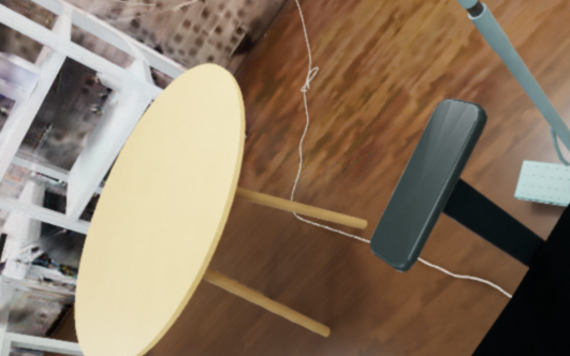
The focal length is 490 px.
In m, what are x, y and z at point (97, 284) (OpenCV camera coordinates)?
(-0.635, 0.362, 1.678)

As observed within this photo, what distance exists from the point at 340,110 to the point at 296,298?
86.3 cm

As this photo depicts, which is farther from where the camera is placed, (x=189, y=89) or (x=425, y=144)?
(x=189, y=89)

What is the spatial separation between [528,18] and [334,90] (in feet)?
3.024

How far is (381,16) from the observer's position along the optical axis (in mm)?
2288

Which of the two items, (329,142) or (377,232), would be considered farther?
(329,142)

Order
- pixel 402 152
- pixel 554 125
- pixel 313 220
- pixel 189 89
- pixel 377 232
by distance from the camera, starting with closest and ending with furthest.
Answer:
pixel 377 232, pixel 554 125, pixel 189 89, pixel 402 152, pixel 313 220

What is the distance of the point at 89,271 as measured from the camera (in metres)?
1.783

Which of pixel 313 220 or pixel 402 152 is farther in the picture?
pixel 313 220

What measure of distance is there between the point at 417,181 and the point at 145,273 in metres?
0.979

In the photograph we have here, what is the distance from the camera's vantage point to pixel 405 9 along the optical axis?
2.175 metres

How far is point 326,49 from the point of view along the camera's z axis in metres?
2.543

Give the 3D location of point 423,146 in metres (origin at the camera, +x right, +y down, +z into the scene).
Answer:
(0.193, -0.044, 0.685)

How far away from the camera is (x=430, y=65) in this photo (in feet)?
6.300

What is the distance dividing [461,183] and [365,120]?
143.7 centimetres

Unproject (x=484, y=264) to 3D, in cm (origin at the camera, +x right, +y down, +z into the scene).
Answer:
(59.0, 25.5, 143.3)

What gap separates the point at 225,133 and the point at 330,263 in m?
0.815

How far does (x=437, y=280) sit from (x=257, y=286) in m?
0.958

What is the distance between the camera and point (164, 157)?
1.636 meters

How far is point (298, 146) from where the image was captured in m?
2.413

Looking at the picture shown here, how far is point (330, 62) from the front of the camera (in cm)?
247.6

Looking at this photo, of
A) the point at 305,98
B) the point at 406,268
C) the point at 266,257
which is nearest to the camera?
the point at 406,268

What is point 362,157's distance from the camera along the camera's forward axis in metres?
2.029
